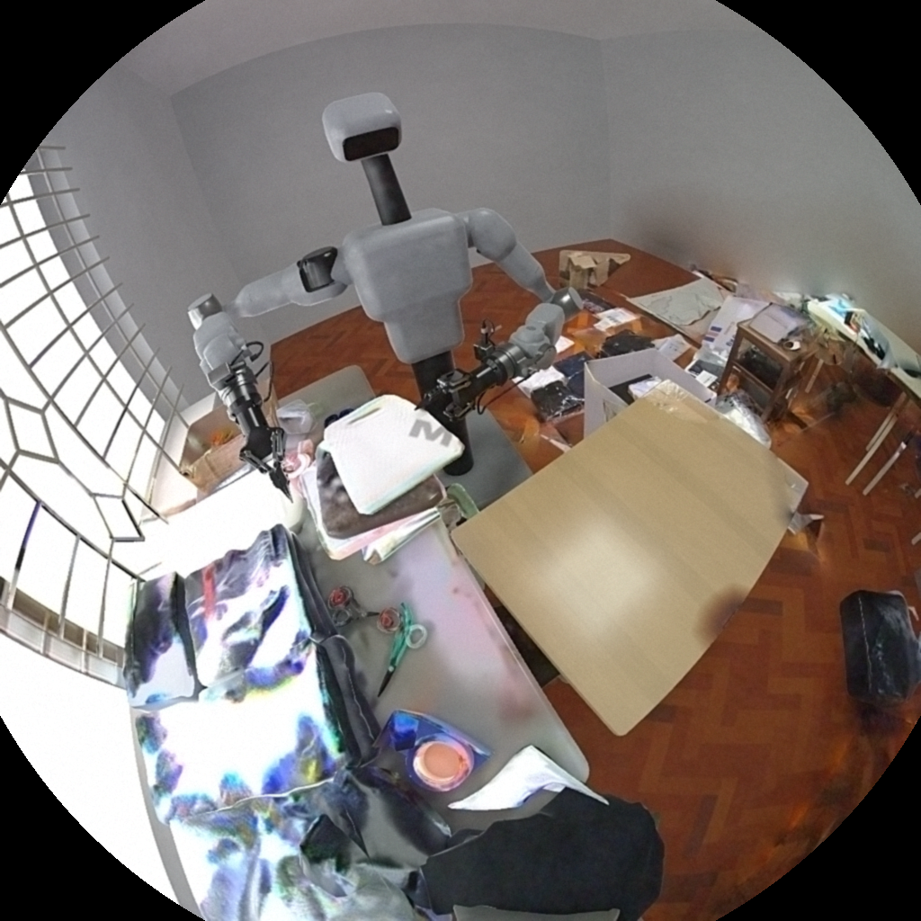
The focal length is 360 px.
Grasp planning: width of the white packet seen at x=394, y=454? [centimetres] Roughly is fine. 20
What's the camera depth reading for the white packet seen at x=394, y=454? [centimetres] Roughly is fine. 60
